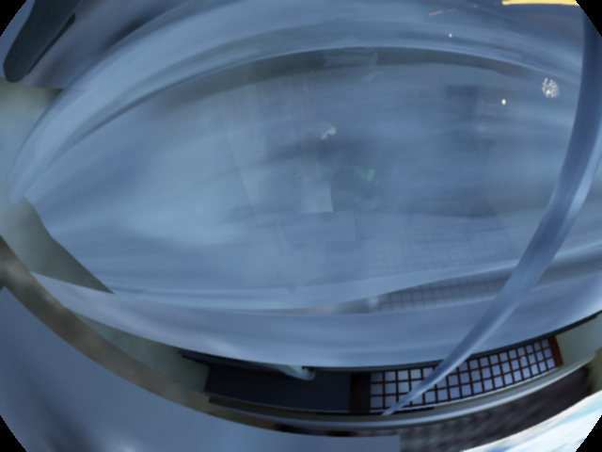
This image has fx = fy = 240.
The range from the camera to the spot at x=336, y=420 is 107.6 cm.
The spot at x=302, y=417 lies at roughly 112.1 cm from the camera.
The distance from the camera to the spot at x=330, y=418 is 109.1 cm.
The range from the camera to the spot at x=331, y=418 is 109.0 cm.
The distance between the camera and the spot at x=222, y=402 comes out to 124.0 cm.
